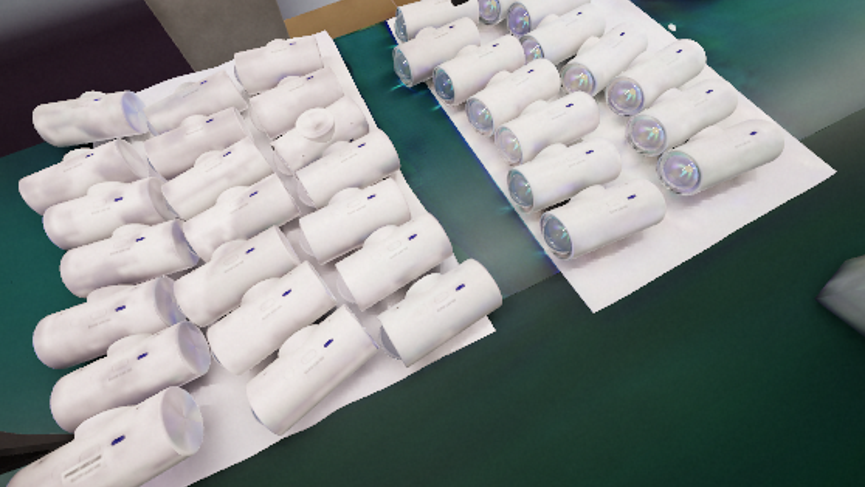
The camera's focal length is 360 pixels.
For a two-finger grasp, how wide is the lamp at (744, 138)?
54 mm
How far is the lamp at (744, 138) from me, looking through this camera?
337 mm
